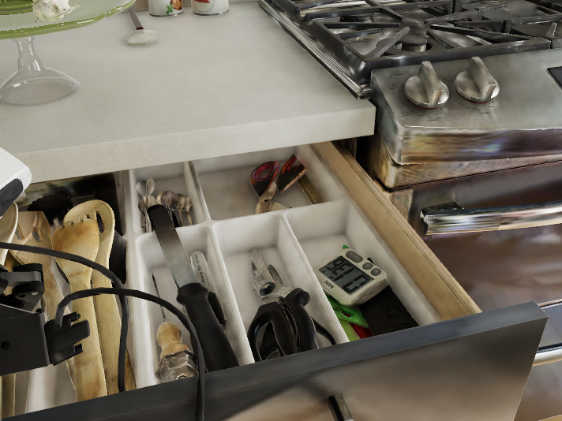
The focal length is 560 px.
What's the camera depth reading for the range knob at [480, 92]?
68.2 centimeters.
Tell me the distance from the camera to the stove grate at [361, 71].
71.7 centimeters.
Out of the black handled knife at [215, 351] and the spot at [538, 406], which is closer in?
The black handled knife at [215, 351].
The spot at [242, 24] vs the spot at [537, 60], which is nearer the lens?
The spot at [537, 60].
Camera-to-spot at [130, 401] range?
38.8 centimeters.
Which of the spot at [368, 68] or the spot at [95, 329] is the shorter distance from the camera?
The spot at [95, 329].
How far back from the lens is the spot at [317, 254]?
70.7 centimeters.
